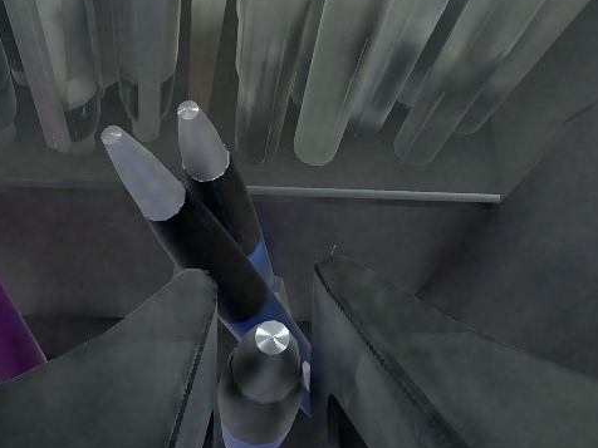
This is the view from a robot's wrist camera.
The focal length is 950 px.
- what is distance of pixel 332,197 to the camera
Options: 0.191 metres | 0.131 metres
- 0.191 metres
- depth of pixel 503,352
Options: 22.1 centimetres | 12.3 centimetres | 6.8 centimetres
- 6.8 centimetres
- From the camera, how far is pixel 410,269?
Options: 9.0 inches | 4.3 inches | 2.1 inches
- 9.0 inches
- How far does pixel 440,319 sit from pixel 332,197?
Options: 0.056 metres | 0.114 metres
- 0.114 metres
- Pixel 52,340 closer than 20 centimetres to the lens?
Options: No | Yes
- No
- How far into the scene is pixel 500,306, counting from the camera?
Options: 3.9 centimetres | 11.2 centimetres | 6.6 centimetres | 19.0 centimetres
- 19.0 centimetres
